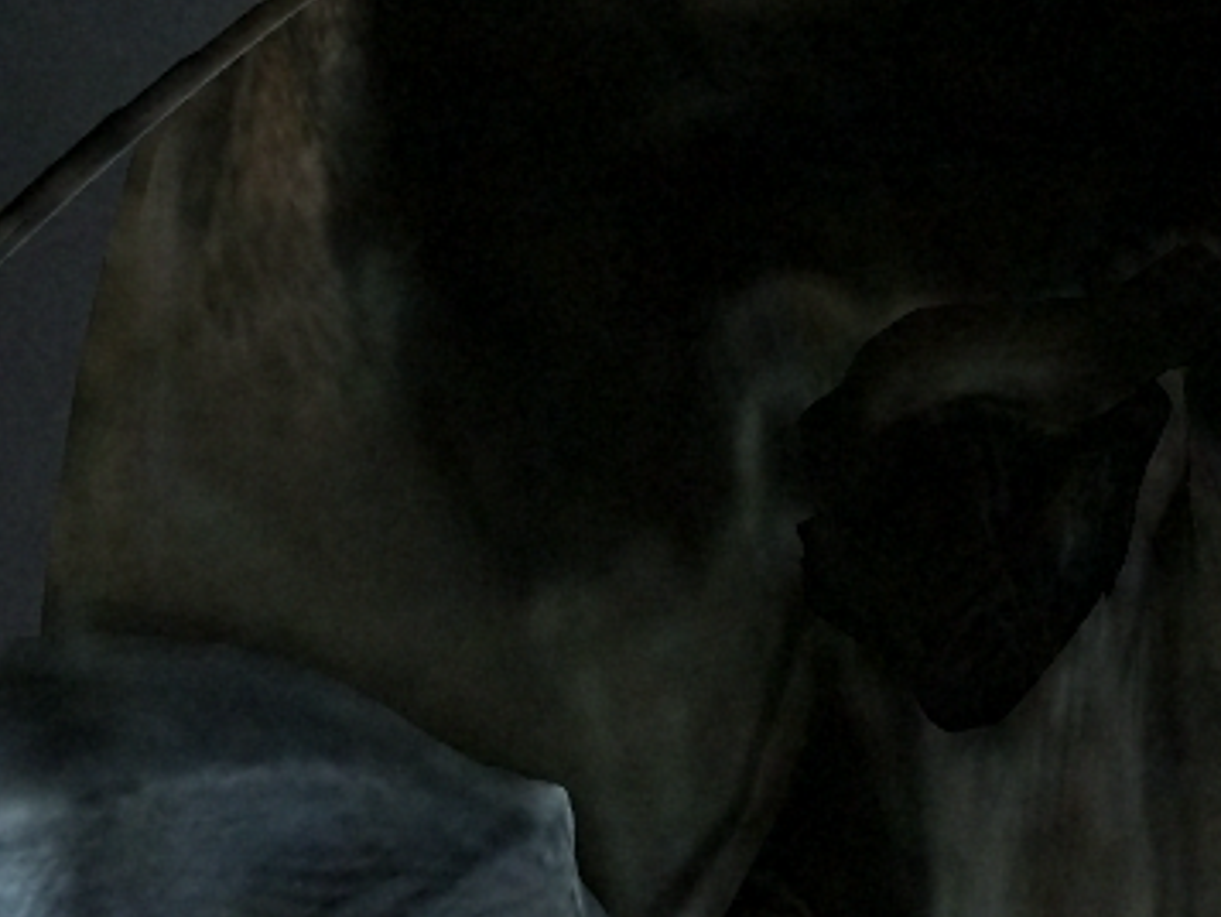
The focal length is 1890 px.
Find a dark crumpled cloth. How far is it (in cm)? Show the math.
Position in the image: (1038, 432)
Edges: (847, 632), (1179, 245)
Span in pixels = √((1179 − 847)² + (632 − 245)²) = 510 px
True span ≈ 9.3 cm
Distance = focal length × true span / span in pixels = 1890 × 9.3 / 510 = 34.5 cm
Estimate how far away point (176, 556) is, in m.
0.34
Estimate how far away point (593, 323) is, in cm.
40.4
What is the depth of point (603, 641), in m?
0.35
